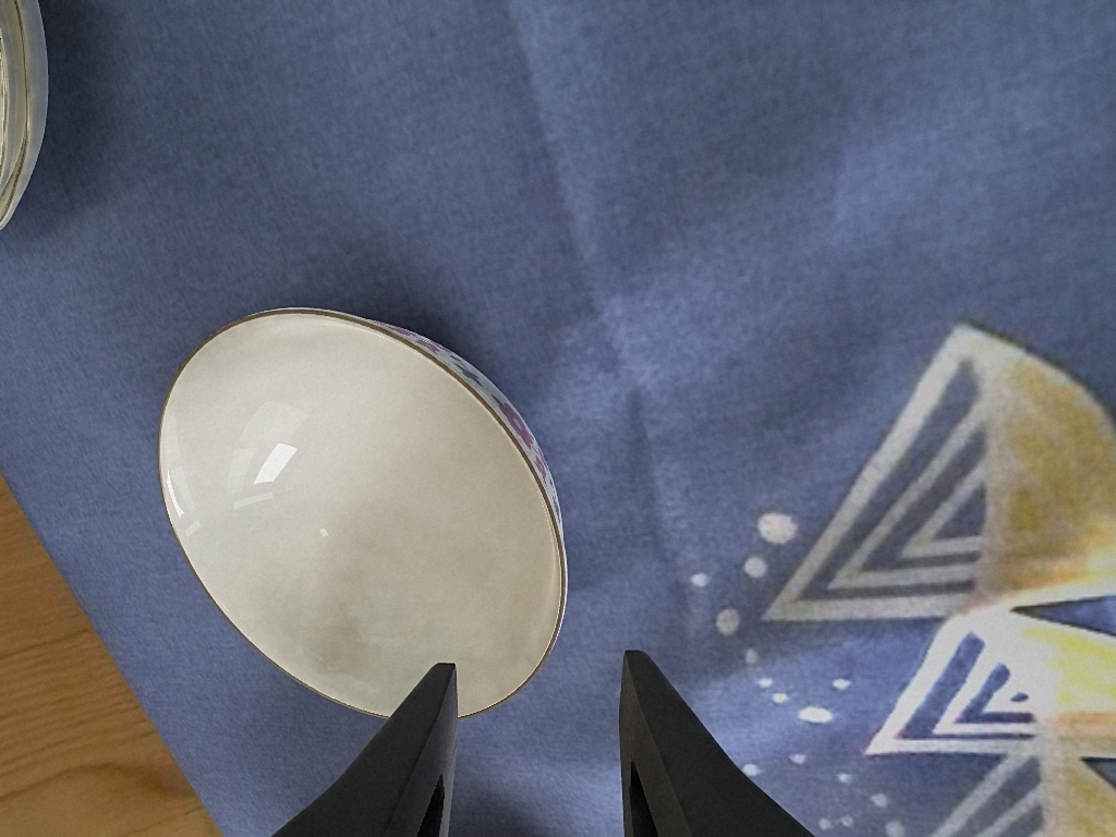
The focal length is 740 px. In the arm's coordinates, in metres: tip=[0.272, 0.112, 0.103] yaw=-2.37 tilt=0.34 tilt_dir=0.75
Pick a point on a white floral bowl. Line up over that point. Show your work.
White floral bowl: at (393, 477)
Going straight down, the gripper lands at: (634, 500)
Gap right in the image ≈ -0.057 m
Gap up in the image ≈ -0.004 m
Image right, in the arm's axes = (cos(yaw), sin(yaw)) = (cos(-2.37), sin(-2.37)) = (-0.717, -0.697)
Image up, in the arm's axes = (-sin(yaw), cos(yaw)) = (0.697, -0.717)
Move = gap right × image right + gap up × image up = -0.057 × (-0.717, -0.697) + (-0.004) × (0.697, -0.717) = (0.038, 0.043) m
Target = tip + move = (0.272, 0.112) + (0.038, 0.043) = (0.310, 0.155) m
Distance to move = √(0.038² + 0.043²) = 0.057 m
Lined up before the move (within 0.02 m)? 0.057 ≥ 0.02, so no
